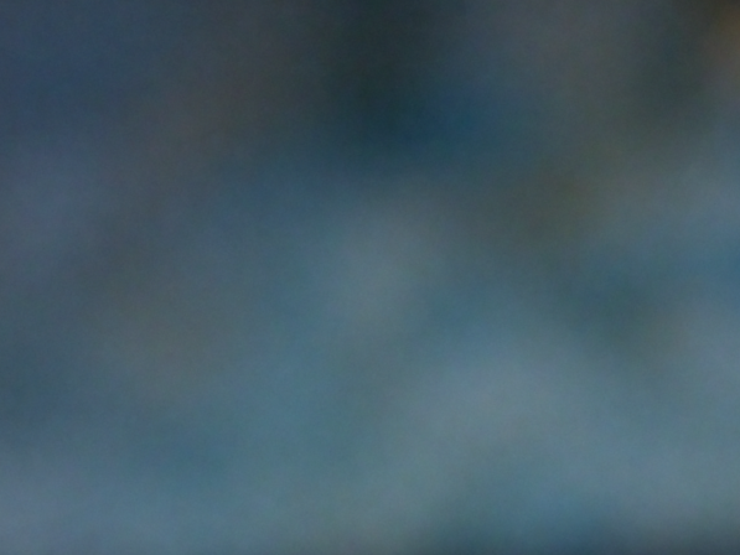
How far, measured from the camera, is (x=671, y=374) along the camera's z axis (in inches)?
162.45

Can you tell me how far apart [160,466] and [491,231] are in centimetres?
35.8

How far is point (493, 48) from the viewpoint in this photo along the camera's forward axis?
13.174 feet

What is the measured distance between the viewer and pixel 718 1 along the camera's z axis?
13.205 feet

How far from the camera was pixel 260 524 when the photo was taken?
412.6 cm

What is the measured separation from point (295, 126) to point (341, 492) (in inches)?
13.41

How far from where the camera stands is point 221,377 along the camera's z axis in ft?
13.385

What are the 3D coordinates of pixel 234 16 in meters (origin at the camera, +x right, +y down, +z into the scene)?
(-0.115, -0.223, 3.981)

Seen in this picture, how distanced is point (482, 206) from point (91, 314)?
0.353 meters

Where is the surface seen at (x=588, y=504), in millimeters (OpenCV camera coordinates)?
(195, 203, 4156)

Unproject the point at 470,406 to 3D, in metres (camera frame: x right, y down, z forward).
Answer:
(0.089, 0.115, 4.114)

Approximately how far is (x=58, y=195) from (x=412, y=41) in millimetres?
332

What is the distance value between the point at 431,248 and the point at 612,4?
10.49 inches

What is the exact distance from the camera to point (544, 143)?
404.7 centimetres

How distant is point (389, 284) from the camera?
4071 millimetres

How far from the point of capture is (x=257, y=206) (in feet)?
13.239

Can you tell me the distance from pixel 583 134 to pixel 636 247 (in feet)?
0.379

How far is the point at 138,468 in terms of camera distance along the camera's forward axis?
4097 mm
